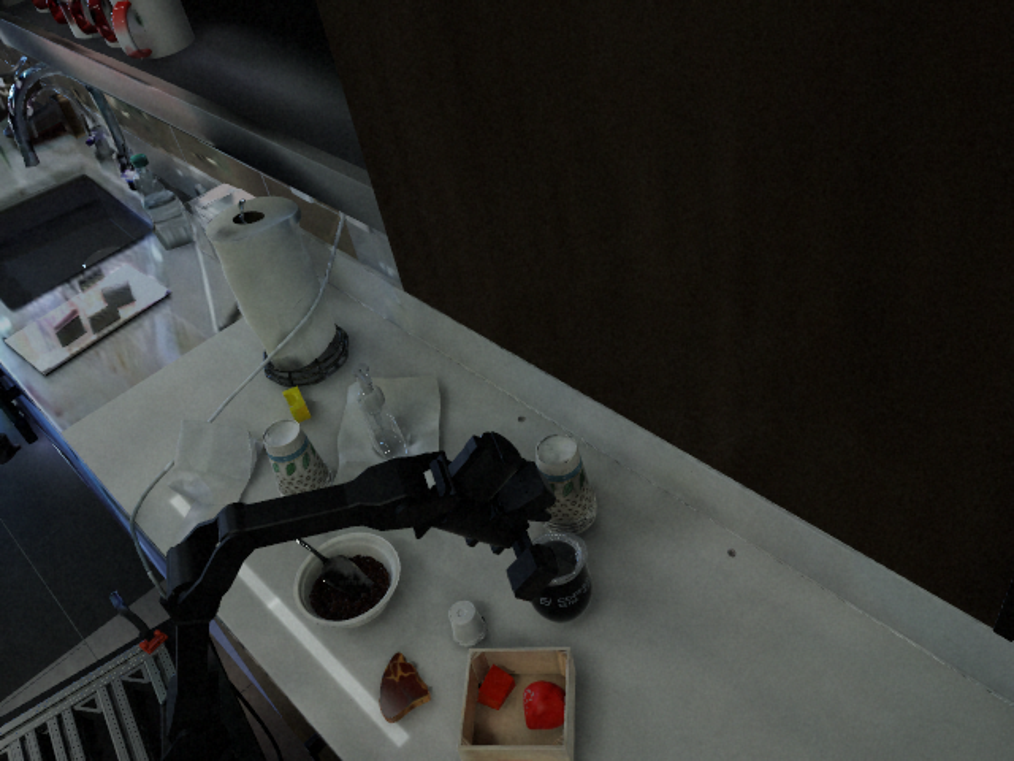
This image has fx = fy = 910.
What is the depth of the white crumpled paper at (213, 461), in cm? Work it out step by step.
True size ≈ 13.1 cm
Edges: (204, 502), (222, 425)
Size in pixels = √((222 - 204)² + (502 - 425)²) = 79 px
Distance = focal length × true size / size in pixels = 910 × 13.1 / 79 = 150.9 cm
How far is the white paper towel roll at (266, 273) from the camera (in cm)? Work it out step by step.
True size ≈ 14.7 cm
Edges: (231, 289), (309, 255)
Size in pixels = √((309 - 231)² + (289 - 255)²) = 85 px
Distance = focal length × true size / size in pixels = 910 × 14.7 / 85 = 157.4 cm
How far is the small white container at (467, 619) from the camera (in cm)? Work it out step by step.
True size ≈ 6.2 cm
Edges: (464, 601), (472, 645)
Size in pixels = √((472 - 464)² + (645 - 601)²) = 45 px
Distance = focal length × true size / size in pixels = 910 × 6.2 / 45 = 125.4 cm
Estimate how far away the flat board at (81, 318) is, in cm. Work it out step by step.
True size ≈ 31.2 cm
Edges: (23, 357), (146, 275)
Size in pixels = √((146 - 23)² + (357 - 275)²) = 148 px
Distance = focal length × true size / size in pixels = 910 × 31.2 / 148 = 191.8 cm
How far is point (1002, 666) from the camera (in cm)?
105.2
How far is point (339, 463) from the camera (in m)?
1.52
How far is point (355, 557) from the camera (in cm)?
135.2
